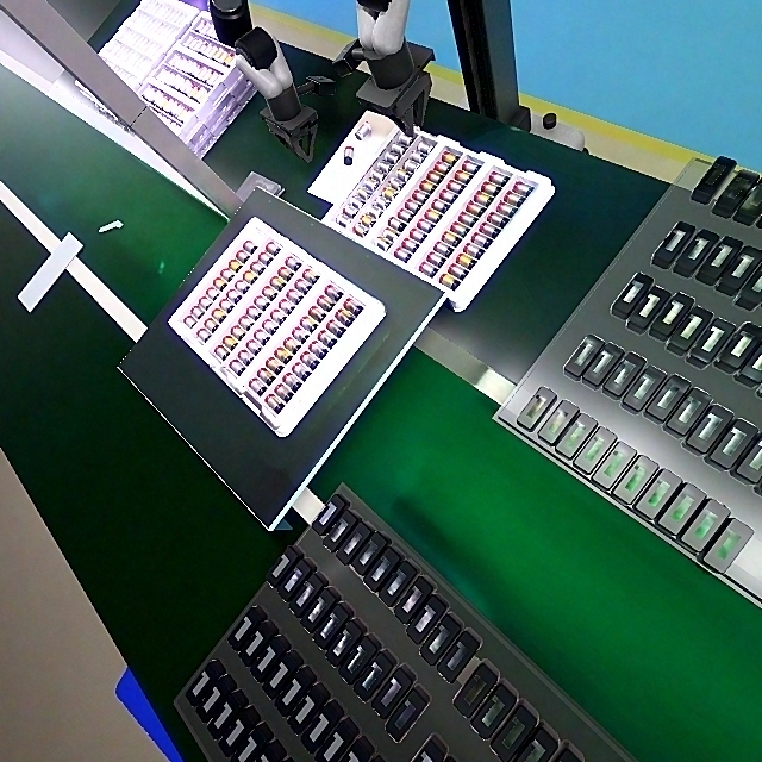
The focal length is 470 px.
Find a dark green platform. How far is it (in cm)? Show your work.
Pixel: (198, 391)
Edge pixels: (199, 455), (358, 241)
Apparent span = sqrt((358 - 199)**2 + (455 - 241)**2) = 267 px
True span ~ 46.0 cm
Distance = focal length * true span / apparent span = 470 * 46.0 / 267 = 81.0 cm
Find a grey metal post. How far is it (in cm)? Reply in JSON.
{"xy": [207, 182], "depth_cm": 88.9}
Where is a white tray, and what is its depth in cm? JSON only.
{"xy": [510, 231], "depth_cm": 77.0}
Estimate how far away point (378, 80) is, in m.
0.620
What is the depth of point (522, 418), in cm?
67.0
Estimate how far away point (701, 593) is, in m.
0.570
